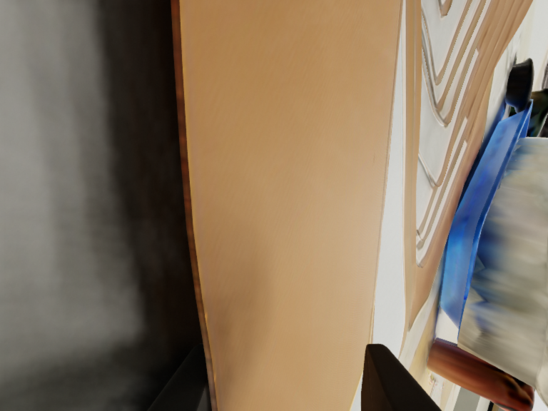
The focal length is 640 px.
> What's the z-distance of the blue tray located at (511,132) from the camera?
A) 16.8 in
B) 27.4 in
B)
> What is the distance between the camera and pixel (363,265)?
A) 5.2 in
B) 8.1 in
B)
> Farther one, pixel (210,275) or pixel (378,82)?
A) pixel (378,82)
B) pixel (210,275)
A)
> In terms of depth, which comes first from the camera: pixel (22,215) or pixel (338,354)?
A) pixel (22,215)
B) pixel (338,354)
A)
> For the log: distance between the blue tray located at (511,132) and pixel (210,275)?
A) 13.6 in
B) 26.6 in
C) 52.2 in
B)
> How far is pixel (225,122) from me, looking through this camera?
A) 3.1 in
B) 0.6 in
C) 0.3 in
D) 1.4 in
A)
